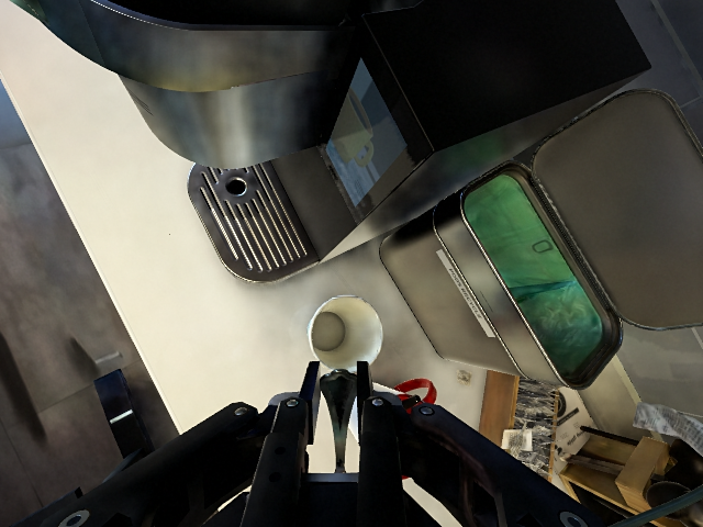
[request] Compute the depth of the point at (x=492, y=101) in camera coordinates. (in cm) Answer in a sentence.
[reply] From the viewpoint of this photo, the point at (x=492, y=101) is 16.2 centimeters away.
[request] How far would I have to move to get from the metal spoon at (x=337, y=402) to the bin at (x=638, y=180) in a straight line, in cm? Answer in a sentence.
[reply] The distance of the metal spoon at (x=337, y=402) from the bin at (x=638, y=180) is about 33.7 centimeters.
[request] From the camera's point of view, is the metal spoon at (x=337, y=402) or the point at (x=322, y=219) farther away? Answer in a sentence.
[reply] Out of the point at (x=322, y=219) and the metal spoon at (x=337, y=402), the one further from the camera is the point at (x=322, y=219).
